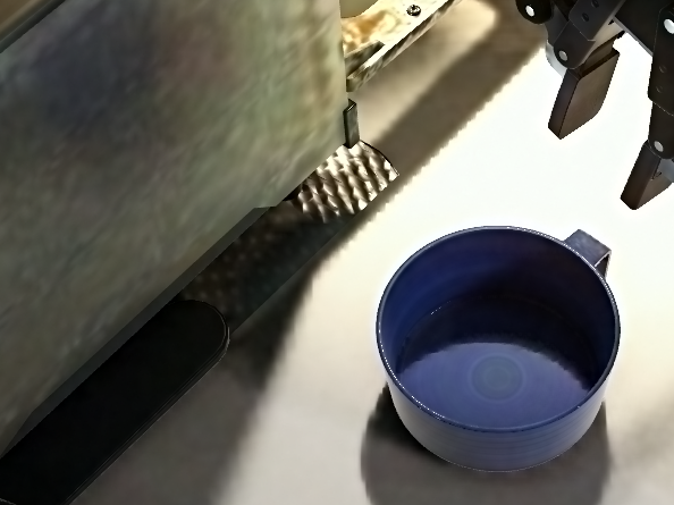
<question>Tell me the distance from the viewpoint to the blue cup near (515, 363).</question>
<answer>85.9 cm, roughly.</answer>
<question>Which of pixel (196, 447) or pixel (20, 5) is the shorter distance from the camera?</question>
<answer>Pixel (20, 5), I think.</answer>
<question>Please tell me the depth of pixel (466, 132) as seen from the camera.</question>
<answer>94.3 cm, roughly.</answer>
